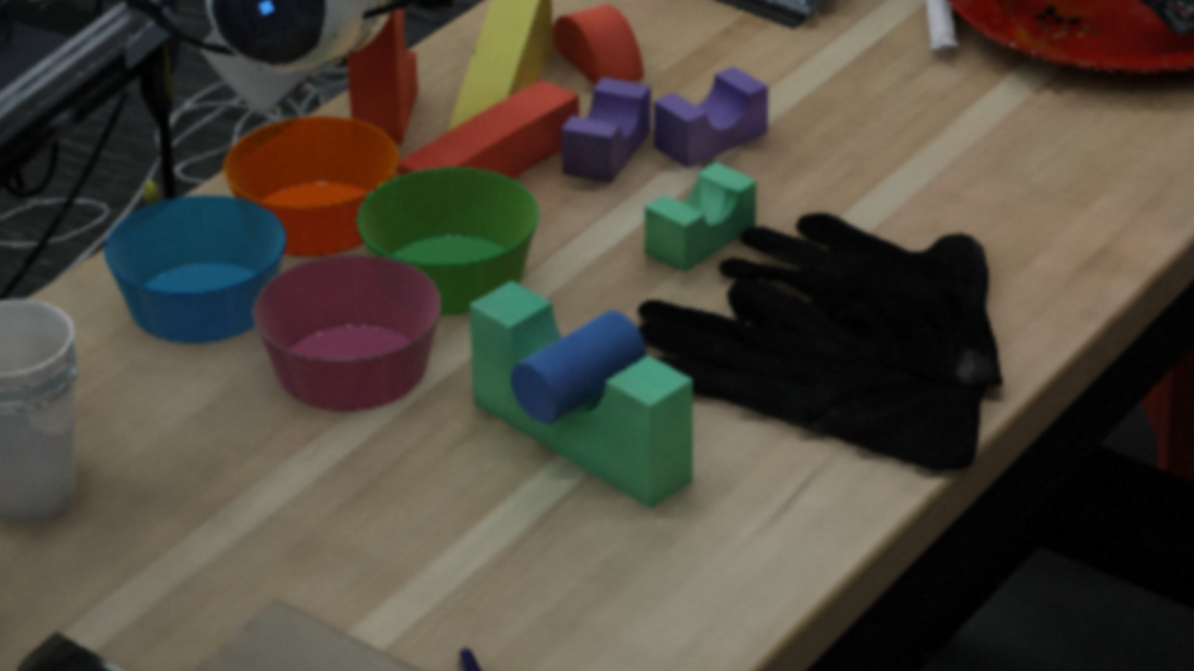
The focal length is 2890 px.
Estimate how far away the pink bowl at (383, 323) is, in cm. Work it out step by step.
True span ~ 11.6 cm
Edge pixels: (259, 333), (435, 333)
Apparent span = 435 - 259 = 176 px
Distance = focal length * true span / apparent span = 2890 * 11.6 / 176 = 190.5 cm
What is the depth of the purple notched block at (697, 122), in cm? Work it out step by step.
True span ~ 8.6 cm
Edge pixels: (654, 141), (767, 93)
Apparent span = sqrt((767 - 654)**2 + (141 - 93)**2) = 123 px
Distance = focal length * true span / apparent span = 2890 * 8.6 / 123 = 202.1 cm
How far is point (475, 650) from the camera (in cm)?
160.3
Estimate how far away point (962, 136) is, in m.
2.033
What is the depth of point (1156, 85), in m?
2.076
